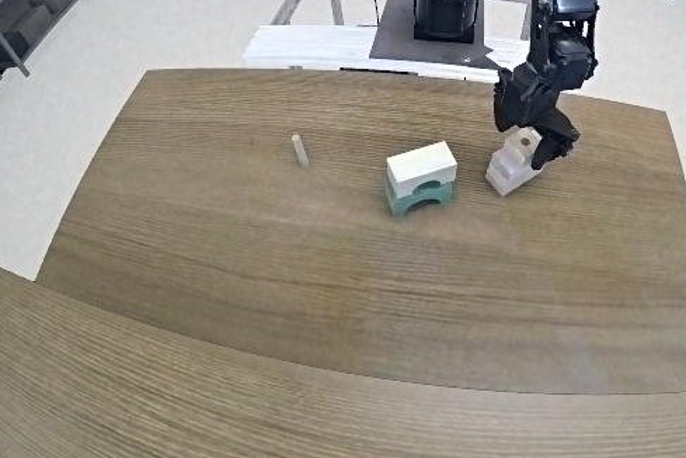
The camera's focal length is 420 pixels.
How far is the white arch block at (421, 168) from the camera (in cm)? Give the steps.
Physical span ~ 6.4 cm
Edges: (390, 179), (454, 158)
Span in pixels = sqrt((454 - 390)**2 + (179 - 158)**2) = 67 px
Depth = focal length * physical span / span in pixels = 420 * 6.4 / 67 = 40.1 cm
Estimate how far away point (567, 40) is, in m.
0.276
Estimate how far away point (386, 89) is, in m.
0.528
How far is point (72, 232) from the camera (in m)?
0.445
